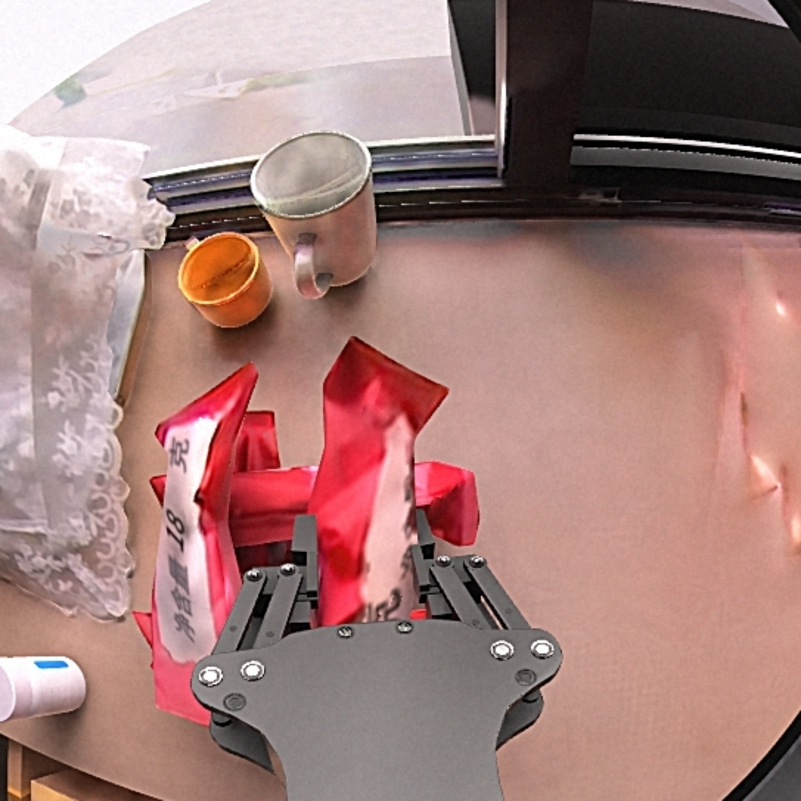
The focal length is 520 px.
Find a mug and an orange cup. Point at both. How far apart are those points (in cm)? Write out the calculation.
Mug: at (306, 207), depth: about 41.9 cm
Orange cup: at (224, 281), depth: about 44.6 cm
Offset in the image plane: about 9.1 cm
Depth offset = 44.6 - 41.9 = 2.7 cm
Straight-line distance = sqrt(offset in the image plane^2 + depth offset^2) = sqrt(9.1^2 + 2.7^2) = 9.5 cm
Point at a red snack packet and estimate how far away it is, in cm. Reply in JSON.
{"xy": [204, 578], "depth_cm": 22.0}
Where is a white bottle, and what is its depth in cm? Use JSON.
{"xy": [53, 683], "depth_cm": 28.7}
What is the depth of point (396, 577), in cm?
15.2
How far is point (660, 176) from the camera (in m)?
0.367
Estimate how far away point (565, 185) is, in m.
0.396
